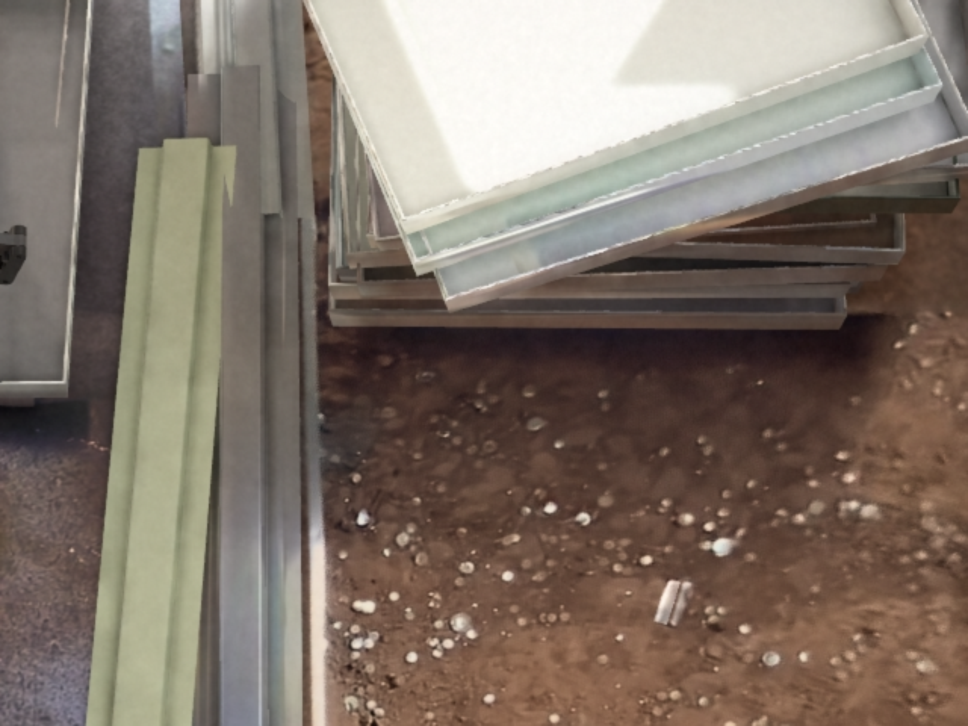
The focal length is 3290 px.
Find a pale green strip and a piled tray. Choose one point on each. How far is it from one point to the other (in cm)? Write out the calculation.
Pale green strip: at (170, 495), depth: about 257.1 cm
Piled tray: at (891, 247), depth: about 249.2 cm
Difference across the image: about 58.5 cm
Depth difference = 257.1 - 249.2 = 7.9 cm
Distance = sqrt(difference across the image^2 + depth difference^2) = sqrt(58.5^2 + 7.9^2) = 59.0 cm
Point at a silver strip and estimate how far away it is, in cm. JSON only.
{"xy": [242, 31], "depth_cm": 276.0}
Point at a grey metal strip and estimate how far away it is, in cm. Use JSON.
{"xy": [230, 690], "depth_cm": 249.9}
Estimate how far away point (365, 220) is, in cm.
253.1
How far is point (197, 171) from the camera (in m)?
2.692
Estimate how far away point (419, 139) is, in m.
2.345
